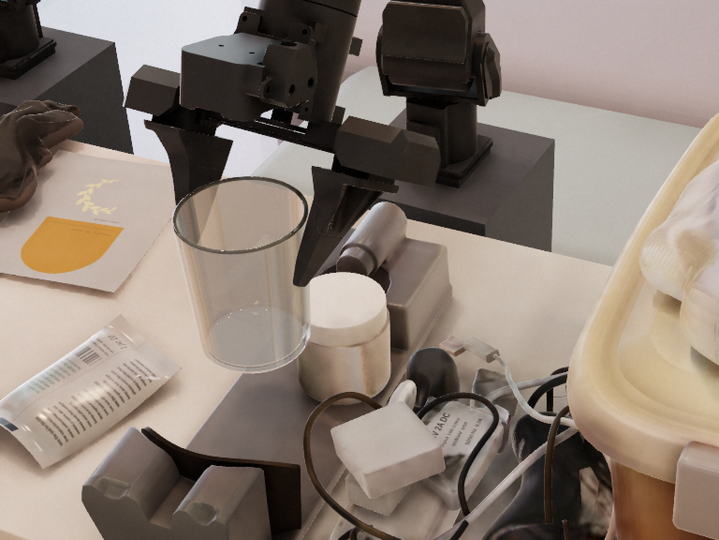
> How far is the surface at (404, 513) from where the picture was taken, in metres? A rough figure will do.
about 0.81 meters
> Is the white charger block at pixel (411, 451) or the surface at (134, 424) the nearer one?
the white charger block at pixel (411, 451)
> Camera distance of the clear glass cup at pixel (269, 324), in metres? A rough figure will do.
about 0.82 meters
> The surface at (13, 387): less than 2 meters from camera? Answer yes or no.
yes
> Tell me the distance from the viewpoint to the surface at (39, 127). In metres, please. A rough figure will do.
about 1.19 meters
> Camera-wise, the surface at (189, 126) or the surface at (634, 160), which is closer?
the surface at (189, 126)
